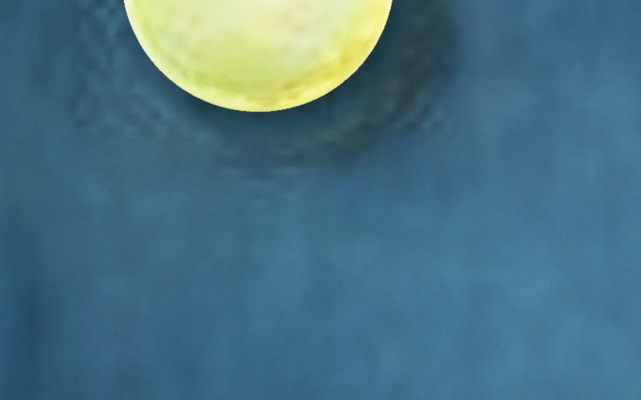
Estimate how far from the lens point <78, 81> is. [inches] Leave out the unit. 35.8
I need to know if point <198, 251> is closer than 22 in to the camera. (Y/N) N
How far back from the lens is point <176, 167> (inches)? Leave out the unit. 35.3
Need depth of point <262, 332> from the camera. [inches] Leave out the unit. 34.5
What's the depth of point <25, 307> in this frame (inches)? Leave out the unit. 34.7
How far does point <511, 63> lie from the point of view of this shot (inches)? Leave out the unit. 35.7
